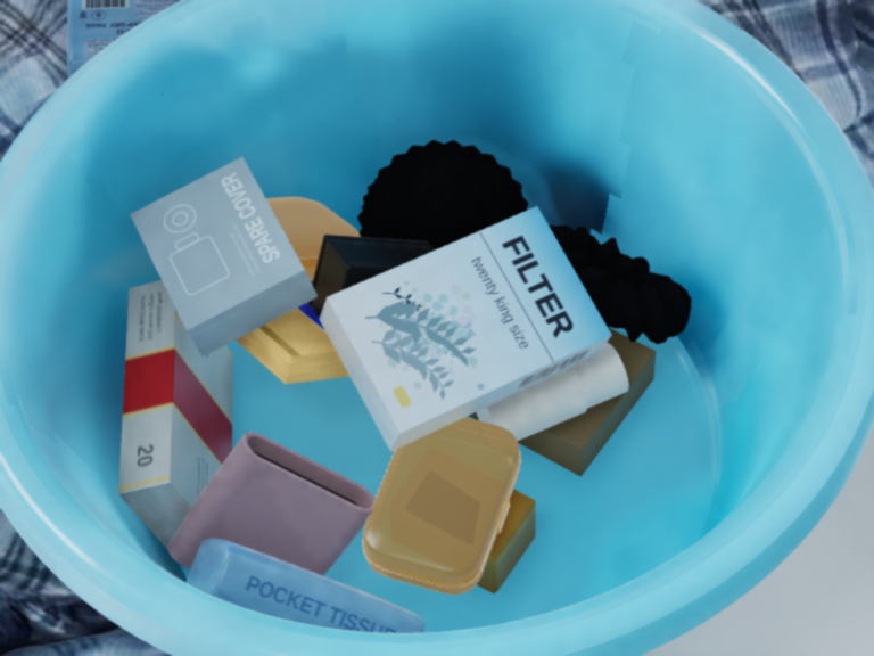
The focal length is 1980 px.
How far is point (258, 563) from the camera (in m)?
0.65
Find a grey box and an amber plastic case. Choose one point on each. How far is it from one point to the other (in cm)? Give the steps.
Grey box: pixel (200, 227), depth ≈ 72.4 cm
Amber plastic case: pixel (451, 483), depth ≈ 69.4 cm
Offset in the image plane ≈ 12.9 cm
Depth offset = 72.4 - 69.4 = 3.0 cm
Distance = √(offset in the image plane² + depth offset²) = √(12.9² + 3.0²) = 13.2 cm
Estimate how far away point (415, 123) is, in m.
0.79
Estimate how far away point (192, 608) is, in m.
0.59
